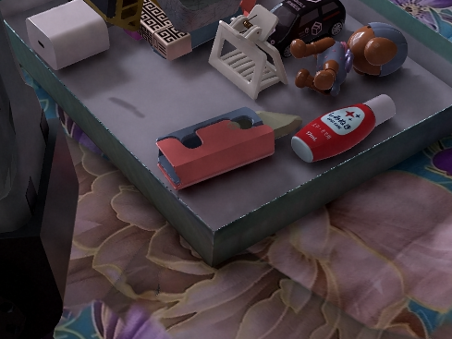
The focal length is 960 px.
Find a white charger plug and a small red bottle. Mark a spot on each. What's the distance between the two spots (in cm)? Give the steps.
White charger plug: at (65, 32), depth: about 66.1 cm
Small red bottle: at (318, 135), depth: about 60.4 cm
Offset across the image: about 18.5 cm
Depth offset = 66.1 - 60.4 = 5.7 cm
Total distance = sqrt(offset across the image^2 + depth offset^2) = sqrt(18.5^2 + 5.7^2) = 19.4 cm
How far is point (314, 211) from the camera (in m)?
0.58
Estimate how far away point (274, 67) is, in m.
0.67
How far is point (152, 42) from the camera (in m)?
0.59
